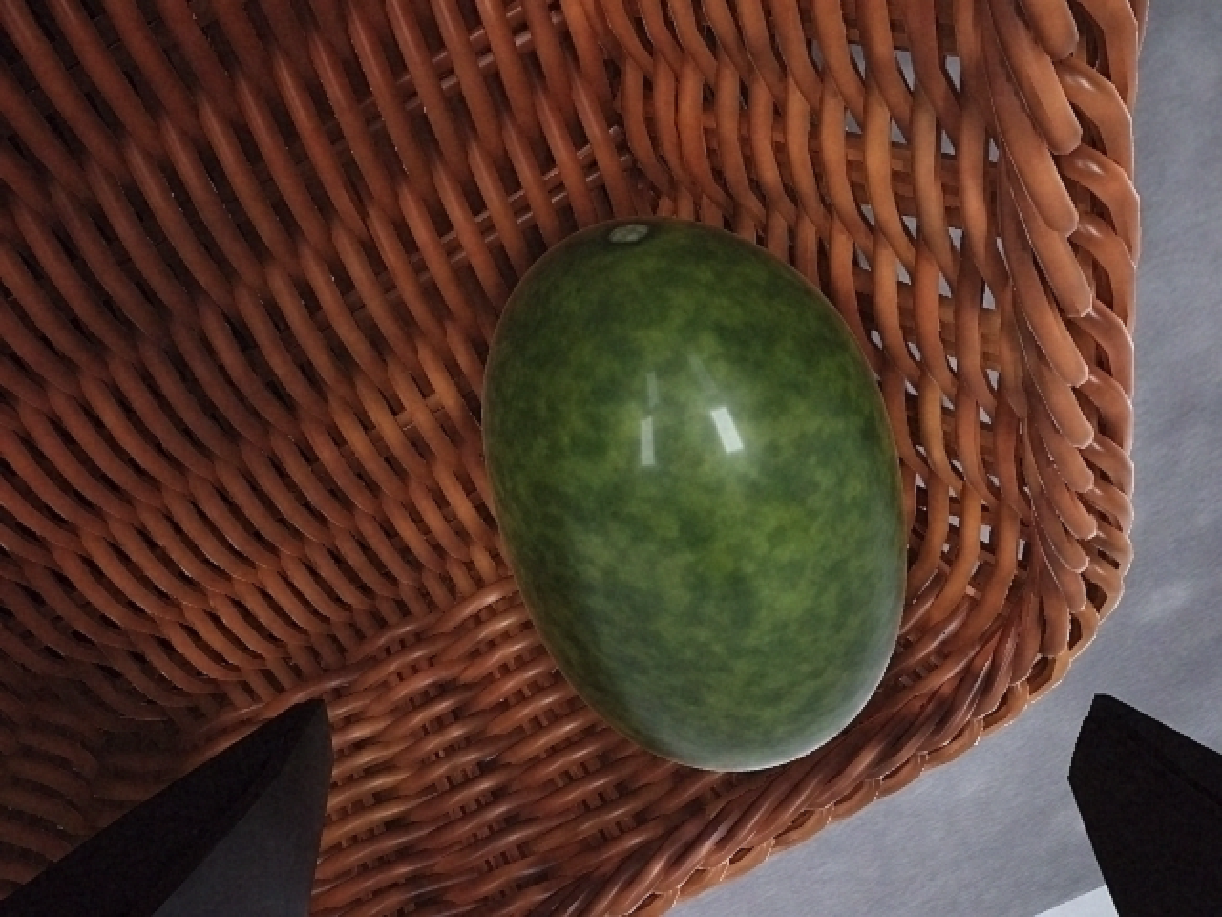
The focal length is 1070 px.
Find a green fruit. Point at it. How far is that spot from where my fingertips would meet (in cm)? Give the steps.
Where the fingertips would meet: pixel (701, 729), depth ≈ 10.7 cm
Green fruit: pixel (737, 426), depth ≈ 12.0 cm
Ahead = object depth - fingertip depth = 12.0 - 10.7 = 1.3 cm
Right of the fingertips ≈ 0.5 cm
Down from the fingertips ≈ -3.1 cm
Distance = √(ahead² + right² + down²) = √(1.3² + 0.5² + (-3.1)²) = 3.4 cm
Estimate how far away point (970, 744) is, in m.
0.179
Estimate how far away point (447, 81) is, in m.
0.137
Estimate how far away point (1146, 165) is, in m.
0.198
